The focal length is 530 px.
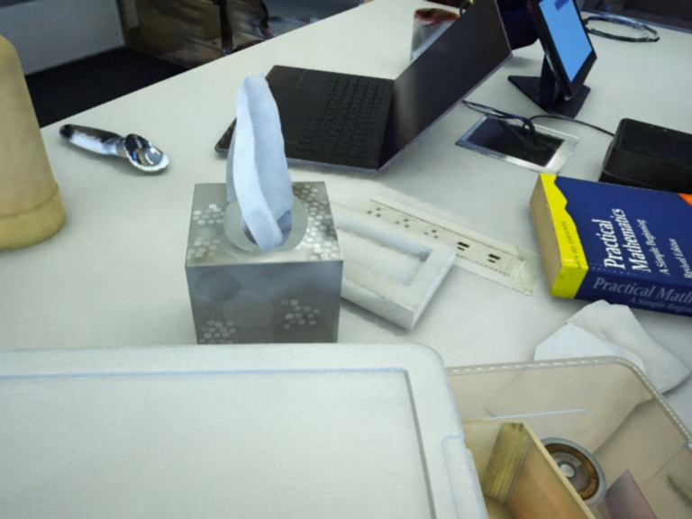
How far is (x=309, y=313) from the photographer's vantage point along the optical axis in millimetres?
416

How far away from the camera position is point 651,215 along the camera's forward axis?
621 mm

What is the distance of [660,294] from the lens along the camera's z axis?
545 mm

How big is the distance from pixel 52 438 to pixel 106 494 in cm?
5.0

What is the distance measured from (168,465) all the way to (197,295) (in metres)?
0.144

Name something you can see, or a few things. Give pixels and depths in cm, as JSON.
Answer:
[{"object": "white rectangular tray", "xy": [406, 257], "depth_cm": 58.6}, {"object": "black tablet", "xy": [559, 84], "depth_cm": 87.5}, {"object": "metal utensil", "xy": [142, 151], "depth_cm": 71.3}, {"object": "black laptop", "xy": [434, 81], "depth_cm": 77.6}]

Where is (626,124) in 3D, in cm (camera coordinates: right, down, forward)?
(40.0, -19.2, 76.1)

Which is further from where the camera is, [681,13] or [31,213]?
[681,13]

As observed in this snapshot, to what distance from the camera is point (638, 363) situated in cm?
47.2

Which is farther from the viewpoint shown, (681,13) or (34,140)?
(681,13)

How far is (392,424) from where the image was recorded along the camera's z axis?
0.289 metres

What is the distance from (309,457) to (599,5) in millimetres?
1708

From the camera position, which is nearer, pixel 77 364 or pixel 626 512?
pixel 77 364

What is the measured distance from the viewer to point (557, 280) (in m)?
0.552

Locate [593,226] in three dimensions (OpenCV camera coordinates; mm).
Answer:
(275, -37, 593)

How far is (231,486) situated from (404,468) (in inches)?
3.37

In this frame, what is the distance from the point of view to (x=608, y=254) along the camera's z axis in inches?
21.91

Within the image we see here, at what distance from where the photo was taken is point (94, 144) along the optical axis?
0.712m
